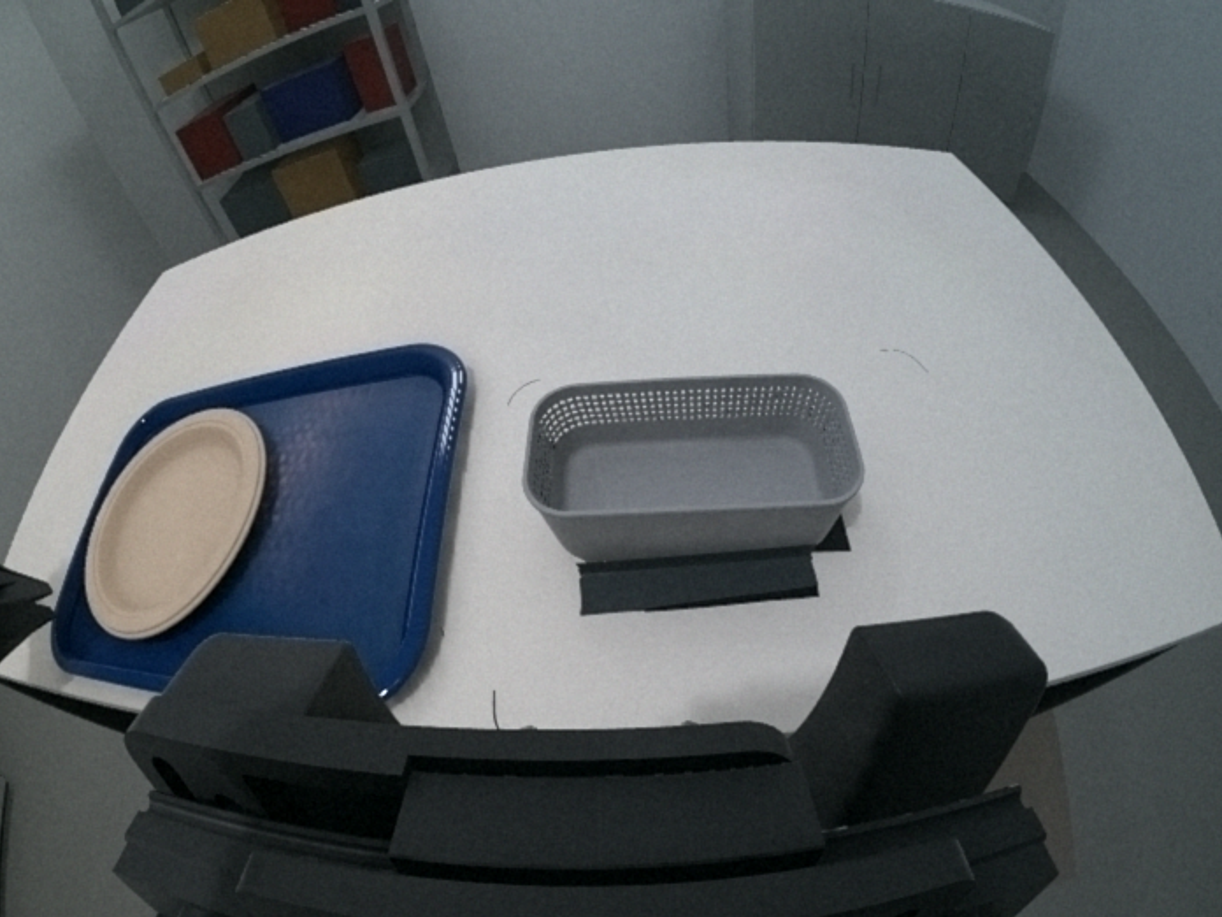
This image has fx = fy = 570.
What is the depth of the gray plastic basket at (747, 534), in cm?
32.3
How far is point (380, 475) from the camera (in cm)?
40.1
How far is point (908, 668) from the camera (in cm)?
4.3
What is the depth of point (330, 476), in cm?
40.8
